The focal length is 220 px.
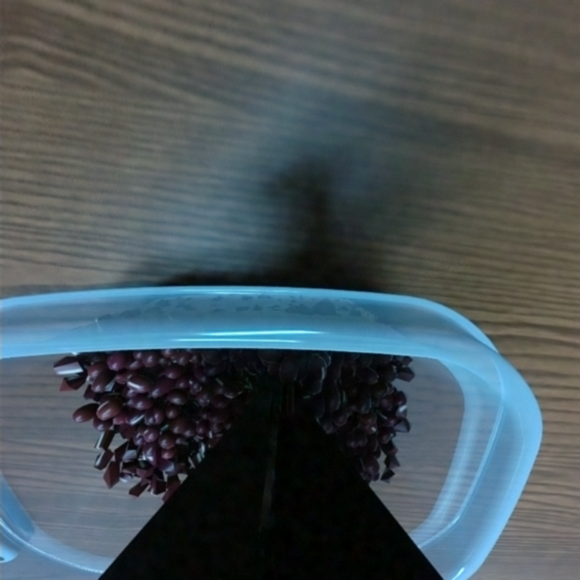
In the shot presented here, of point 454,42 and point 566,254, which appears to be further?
point 566,254

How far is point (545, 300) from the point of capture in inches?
4.91

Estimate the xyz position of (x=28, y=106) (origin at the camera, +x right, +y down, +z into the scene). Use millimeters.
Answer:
(-106, -75, 91)

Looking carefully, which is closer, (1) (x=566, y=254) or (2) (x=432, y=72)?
(2) (x=432, y=72)

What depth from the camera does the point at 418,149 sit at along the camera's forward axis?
0.099m

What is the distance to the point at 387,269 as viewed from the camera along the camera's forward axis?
117 mm

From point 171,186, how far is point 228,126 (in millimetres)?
36

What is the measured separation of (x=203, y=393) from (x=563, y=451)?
259 mm

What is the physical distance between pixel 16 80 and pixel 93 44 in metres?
0.034

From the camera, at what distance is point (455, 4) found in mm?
84

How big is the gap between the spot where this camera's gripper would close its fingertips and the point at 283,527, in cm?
6.4

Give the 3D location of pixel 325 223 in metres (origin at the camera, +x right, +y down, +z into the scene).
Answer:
(0.017, -0.032, 0.108)

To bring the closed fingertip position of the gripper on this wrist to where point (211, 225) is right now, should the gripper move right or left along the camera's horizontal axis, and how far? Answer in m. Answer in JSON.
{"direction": "left", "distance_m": 0.034}

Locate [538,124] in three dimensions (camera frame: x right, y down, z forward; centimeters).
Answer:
(10.9, -7.2, 9.8)

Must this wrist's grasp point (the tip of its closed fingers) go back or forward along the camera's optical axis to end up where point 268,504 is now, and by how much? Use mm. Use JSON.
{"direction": "back", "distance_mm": 62}

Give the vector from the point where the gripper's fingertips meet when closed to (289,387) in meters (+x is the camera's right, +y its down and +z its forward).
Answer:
(0.003, -0.009, -0.032)

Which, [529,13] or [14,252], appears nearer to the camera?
[529,13]

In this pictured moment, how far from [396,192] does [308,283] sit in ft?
0.197

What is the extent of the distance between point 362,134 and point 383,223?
40mm

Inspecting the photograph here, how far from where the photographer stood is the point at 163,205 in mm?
104

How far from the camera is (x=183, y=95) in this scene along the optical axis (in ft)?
0.298

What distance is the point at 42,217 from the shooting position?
104 mm

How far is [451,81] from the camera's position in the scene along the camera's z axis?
9.2 centimetres

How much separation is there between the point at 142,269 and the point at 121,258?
11 millimetres

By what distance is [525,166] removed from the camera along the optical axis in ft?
0.337
